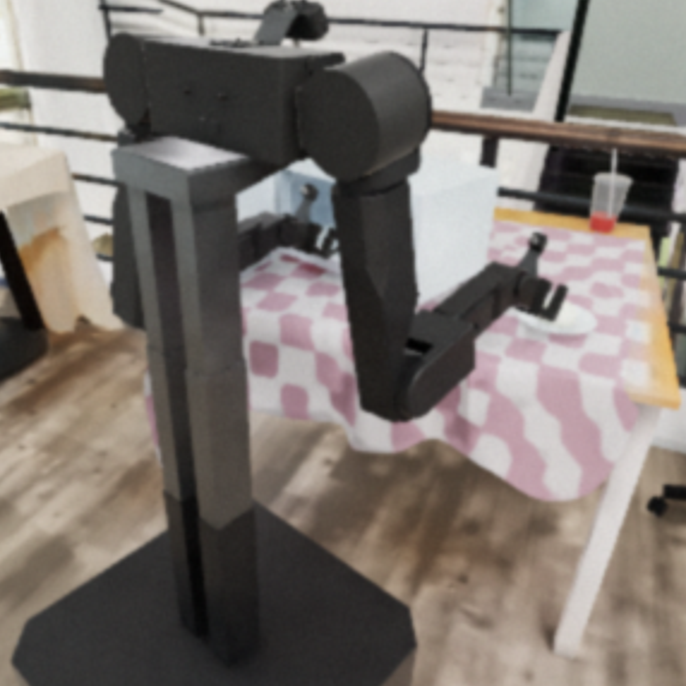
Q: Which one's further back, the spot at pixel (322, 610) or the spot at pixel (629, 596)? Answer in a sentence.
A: The farther one is the spot at pixel (629, 596).
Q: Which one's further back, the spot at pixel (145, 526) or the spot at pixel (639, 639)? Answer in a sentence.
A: The farther one is the spot at pixel (145, 526).
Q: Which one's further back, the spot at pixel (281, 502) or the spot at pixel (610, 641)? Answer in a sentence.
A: The farther one is the spot at pixel (281, 502).
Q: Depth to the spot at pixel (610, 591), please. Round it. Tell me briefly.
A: Depth: 1.7 metres.
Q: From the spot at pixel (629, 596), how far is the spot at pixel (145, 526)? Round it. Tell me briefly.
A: Straight line: 1.3 metres.
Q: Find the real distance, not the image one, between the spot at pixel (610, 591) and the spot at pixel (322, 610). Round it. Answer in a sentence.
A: It comes to 0.8 metres.
